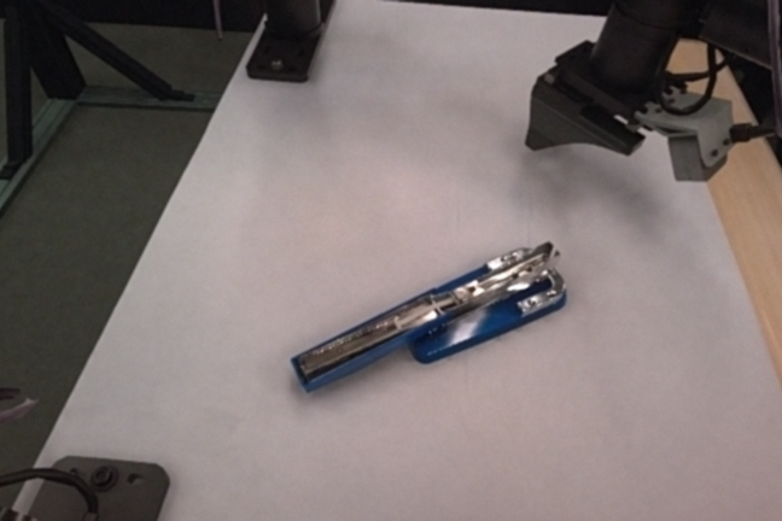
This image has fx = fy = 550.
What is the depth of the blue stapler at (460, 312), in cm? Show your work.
Physical span ≈ 21.2 cm
Endpoints: (300, 383), (556, 271)
Span in pixels = √((556 − 300)² + (383 − 271)²) = 279 px
Depth = focal length × physical span / span in pixels = 550 × 21.2 / 279 = 41.8 cm
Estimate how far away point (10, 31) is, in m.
1.38
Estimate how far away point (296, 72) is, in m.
0.60
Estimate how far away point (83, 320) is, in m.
1.16
